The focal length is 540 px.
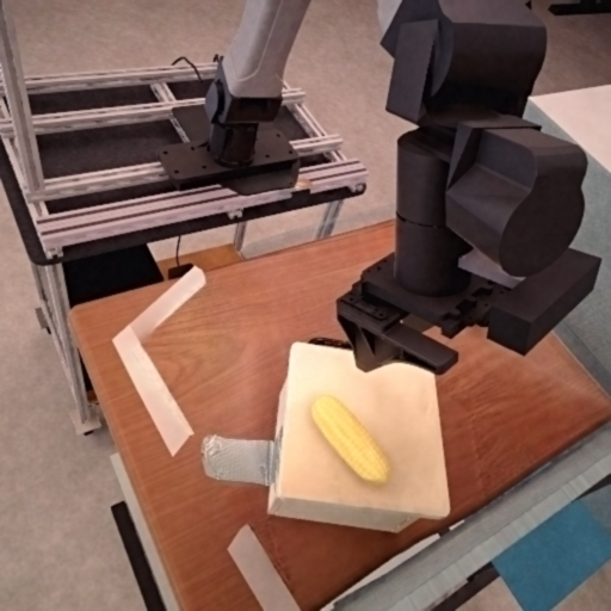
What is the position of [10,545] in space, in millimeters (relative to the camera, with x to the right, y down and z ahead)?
(-567, 461, 1027)

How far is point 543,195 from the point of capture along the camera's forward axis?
0.891 ft

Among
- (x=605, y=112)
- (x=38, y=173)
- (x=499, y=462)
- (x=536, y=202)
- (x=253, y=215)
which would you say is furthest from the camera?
(x=605, y=112)

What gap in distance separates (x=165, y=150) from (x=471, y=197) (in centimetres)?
55.4

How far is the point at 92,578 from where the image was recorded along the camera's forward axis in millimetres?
1027

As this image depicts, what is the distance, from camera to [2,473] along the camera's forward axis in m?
1.098

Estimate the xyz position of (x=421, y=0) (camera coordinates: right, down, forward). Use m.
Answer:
(0.065, -0.171, 0.300)

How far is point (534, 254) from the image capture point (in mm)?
293

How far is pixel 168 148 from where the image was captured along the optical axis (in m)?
0.745

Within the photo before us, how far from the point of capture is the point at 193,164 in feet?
2.425

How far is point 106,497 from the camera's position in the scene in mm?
1118

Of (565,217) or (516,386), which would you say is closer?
(565,217)

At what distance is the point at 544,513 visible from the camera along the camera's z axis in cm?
28.1

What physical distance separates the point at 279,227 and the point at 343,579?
1.307m

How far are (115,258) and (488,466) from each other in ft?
2.152

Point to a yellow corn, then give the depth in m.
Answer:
[326,415], 0.455 m

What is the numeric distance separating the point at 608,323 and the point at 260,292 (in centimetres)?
51.2

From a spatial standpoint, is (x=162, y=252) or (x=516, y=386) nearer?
(x=516, y=386)
